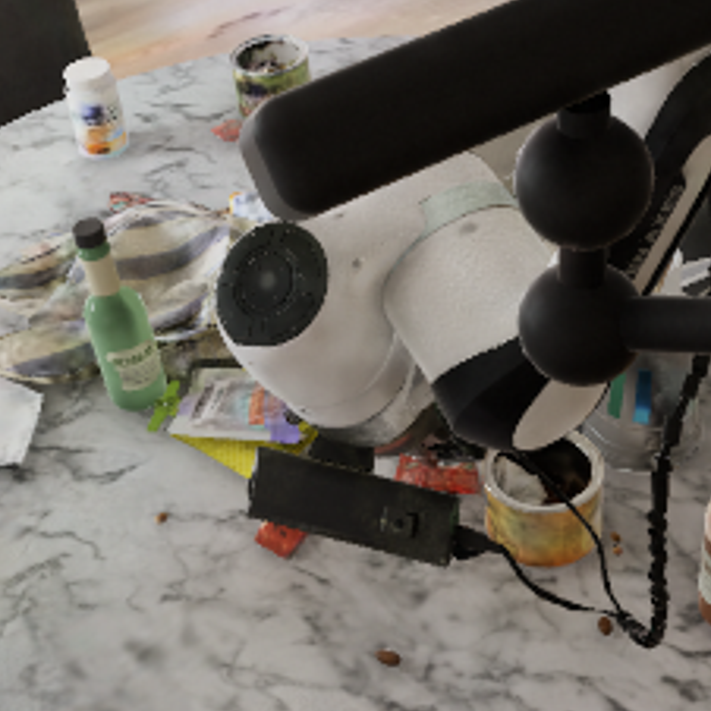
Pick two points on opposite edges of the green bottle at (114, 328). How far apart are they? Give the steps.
Physical size: about 4.8 cm
Edge pixels: (88, 336), (147, 319)
Size in the image = sqrt((147 - 88)^2 + (336 - 319)^2) = 61 px
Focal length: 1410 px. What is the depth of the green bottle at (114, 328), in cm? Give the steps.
Depth = focal length * physical size / size in the image = 1410 * 4.8 / 61 = 111.0 cm
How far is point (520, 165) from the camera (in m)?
0.376
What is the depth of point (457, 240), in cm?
75.2
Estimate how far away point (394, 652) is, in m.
0.947
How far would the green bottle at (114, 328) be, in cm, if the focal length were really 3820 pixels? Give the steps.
Depth = focal length * physical size / size in the image = 3820 * 4.8 / 61 = 300.6 cm
